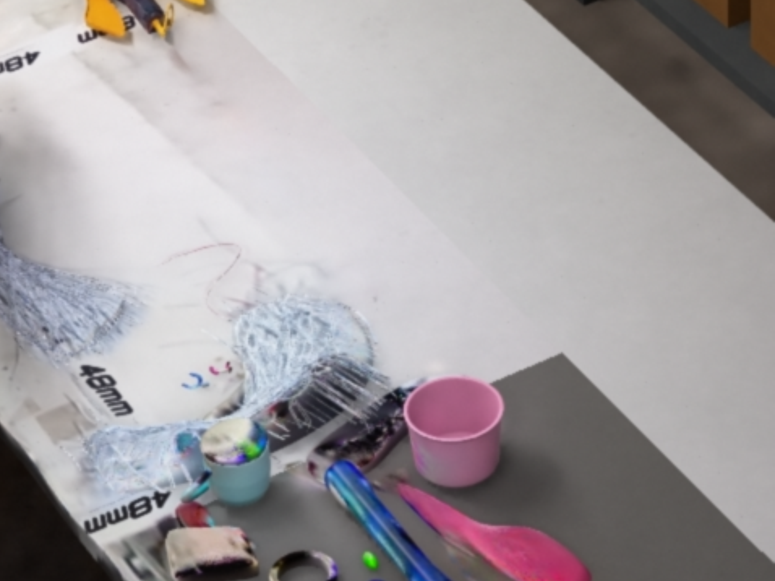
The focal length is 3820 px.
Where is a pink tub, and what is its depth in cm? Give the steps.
Pixel: (464, 404)
Edges: (453, 376), (453, 488)
Size in the image = 488 - 376 = 112 px
True size ≈ 12.4 cm
Depth = focal length * true size / size in the image = 3820 * 12.4 / 112 = 422.9 cm
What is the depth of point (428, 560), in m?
4.027
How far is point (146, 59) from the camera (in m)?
4.838
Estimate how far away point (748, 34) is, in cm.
580.5
